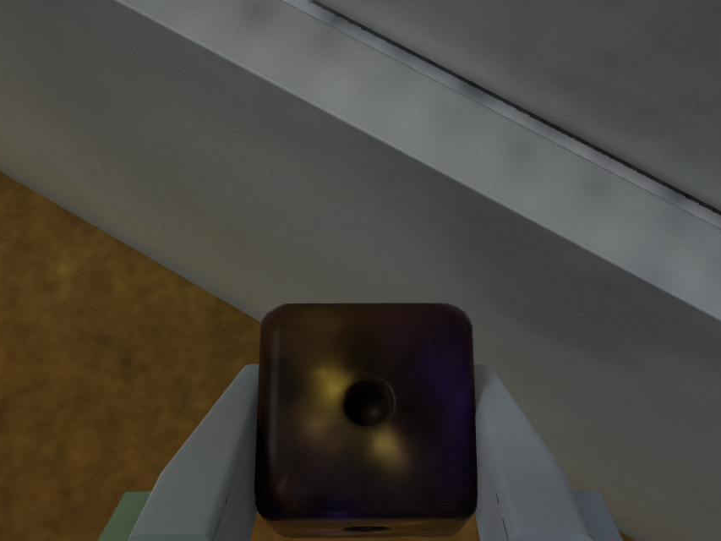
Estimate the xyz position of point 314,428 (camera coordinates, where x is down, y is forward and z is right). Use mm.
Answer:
(26, 164, -8)

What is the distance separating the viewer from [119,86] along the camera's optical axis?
270 millimetres

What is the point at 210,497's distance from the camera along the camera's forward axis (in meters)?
0.13

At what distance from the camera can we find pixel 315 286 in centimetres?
34.0

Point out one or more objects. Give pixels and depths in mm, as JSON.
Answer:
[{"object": "dark brown block", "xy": [382, 381], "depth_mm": 167}]

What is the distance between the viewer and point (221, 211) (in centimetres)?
32.3

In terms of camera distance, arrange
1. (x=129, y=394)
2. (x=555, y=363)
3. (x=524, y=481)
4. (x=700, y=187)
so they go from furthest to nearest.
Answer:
(x=129, y=394) > (x=555, y=363) > (x=700, y=187) > (x=524, y=481)

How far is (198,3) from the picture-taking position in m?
0.22

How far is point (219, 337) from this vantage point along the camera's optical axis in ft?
1.45

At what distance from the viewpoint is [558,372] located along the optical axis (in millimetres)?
277

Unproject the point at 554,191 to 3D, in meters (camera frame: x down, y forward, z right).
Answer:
(-0.016, 0.204, 0.040)

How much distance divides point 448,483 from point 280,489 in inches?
1.07

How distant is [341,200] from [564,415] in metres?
0.11

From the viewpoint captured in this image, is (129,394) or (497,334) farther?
(129,394)

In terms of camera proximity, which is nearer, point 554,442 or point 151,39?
point 151,39

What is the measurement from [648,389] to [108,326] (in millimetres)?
269

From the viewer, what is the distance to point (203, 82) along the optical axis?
23.4cm

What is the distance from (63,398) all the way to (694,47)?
337 mm
